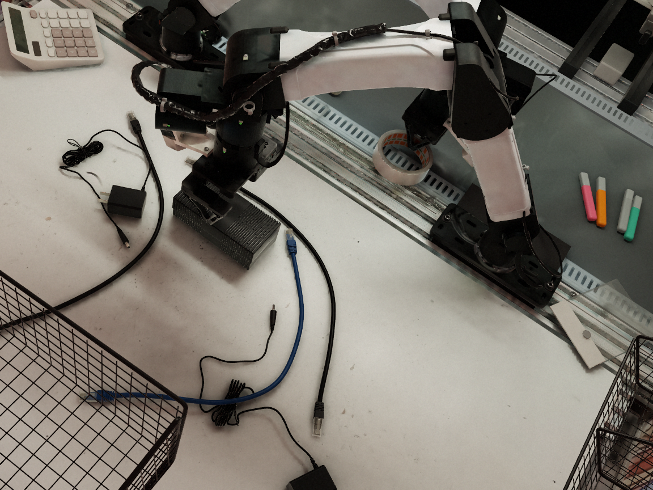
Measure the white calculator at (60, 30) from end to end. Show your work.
Actual size ≈ 14.8 cm
Edge pixels: (7, 37), (96, 27)
Size in the image = √((96 − 7)² + (37 − 27)²) = 90 px
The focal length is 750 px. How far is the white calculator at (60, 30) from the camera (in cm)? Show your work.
Depth = focal length × actual size / size in the image = 750 × 14.8 / 90 = 123.3 cm
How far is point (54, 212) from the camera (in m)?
1.060
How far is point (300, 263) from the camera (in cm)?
108.6
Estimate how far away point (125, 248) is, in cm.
105.0
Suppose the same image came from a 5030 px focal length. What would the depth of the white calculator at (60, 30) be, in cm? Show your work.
Depth = focal length × actual size / size in the image = 5030 × 14.8 / 90 = 827.2 cm
